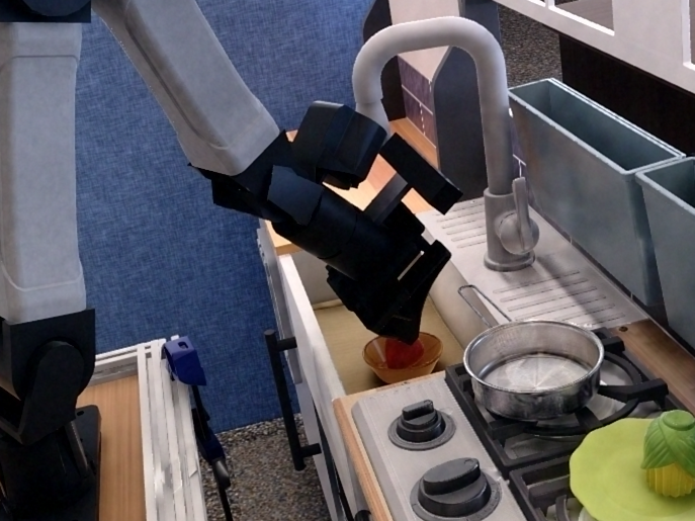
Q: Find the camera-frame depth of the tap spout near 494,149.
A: 92.1 cm
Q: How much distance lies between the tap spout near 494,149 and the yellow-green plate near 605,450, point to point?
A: 36.0 cm
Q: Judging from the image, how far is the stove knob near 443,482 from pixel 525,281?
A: 33.2 cm
